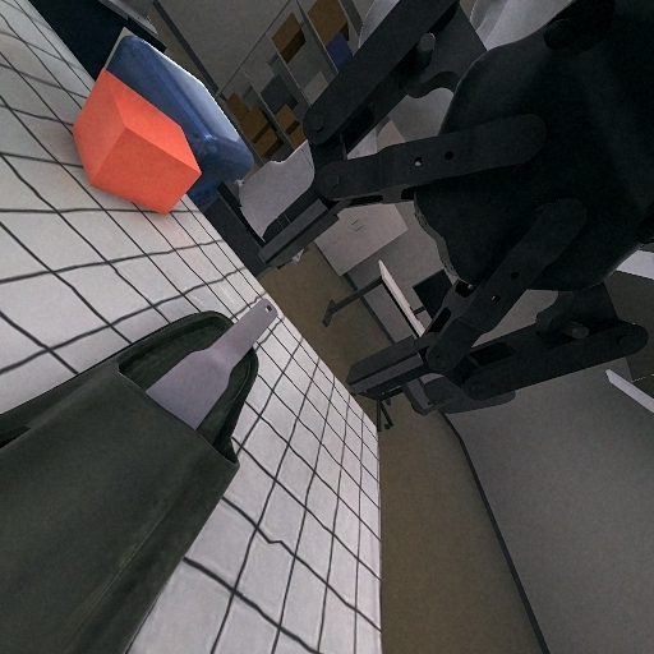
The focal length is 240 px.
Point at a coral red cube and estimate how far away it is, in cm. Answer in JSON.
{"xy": [137, 155], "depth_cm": 21.4}
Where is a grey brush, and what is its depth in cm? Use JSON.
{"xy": [216, 364], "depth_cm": 18.1}
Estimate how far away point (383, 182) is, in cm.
8.3
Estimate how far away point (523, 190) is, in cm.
7.8
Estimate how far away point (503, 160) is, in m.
0.071
